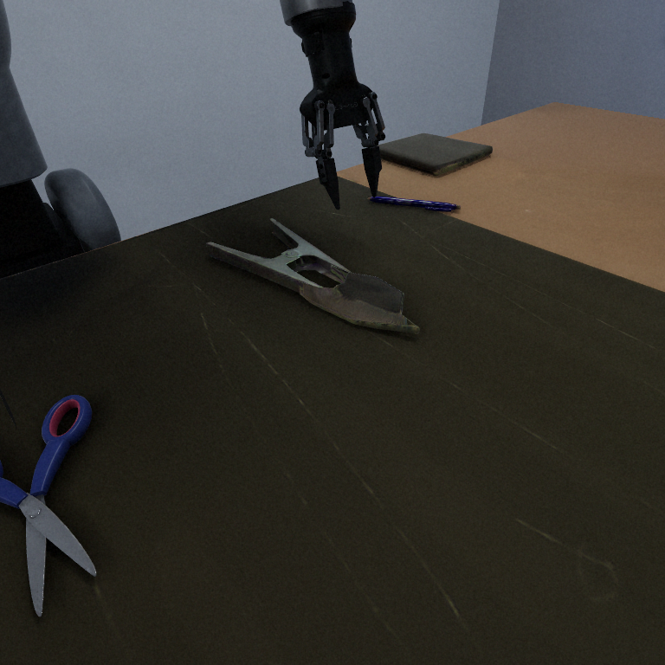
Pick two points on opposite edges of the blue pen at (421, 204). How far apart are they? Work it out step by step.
Real size ≈ 15.0 cm
Opposite edges: (368, 199), (460, 208)
Size in pixels = √((460 - 368)² + (208 - 199)²) = 92 px
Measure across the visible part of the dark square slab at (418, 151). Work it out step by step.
Real size ≈ 19.9 cm
Opposite edges: (380, 144), (471, 162)
Size in pixels = √((471 - 380)² + (162 - 144)²) = 93 px
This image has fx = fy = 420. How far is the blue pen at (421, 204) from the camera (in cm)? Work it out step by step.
Depth = focal length · real size / size in pixels = 420 · 15.0 / 92 = 68.5 cm
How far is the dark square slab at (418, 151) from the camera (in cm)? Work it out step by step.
Depth = focal length · real size / size in pixels = 420 · 19.9 / 93 = 89.9 cm
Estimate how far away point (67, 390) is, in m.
0.368
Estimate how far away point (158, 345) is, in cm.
41.6
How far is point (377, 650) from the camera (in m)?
0.224
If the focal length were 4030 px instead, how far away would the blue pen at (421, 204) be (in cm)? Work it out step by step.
Depth = focal length · real size / size in pixels = 4030 · 15.0 / 92 = 657.1 cm
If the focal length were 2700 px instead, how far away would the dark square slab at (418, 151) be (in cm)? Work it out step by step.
Depth = focal length · real size / size in pixels = 2700 · 19.9 / 93 = 577.7 cm
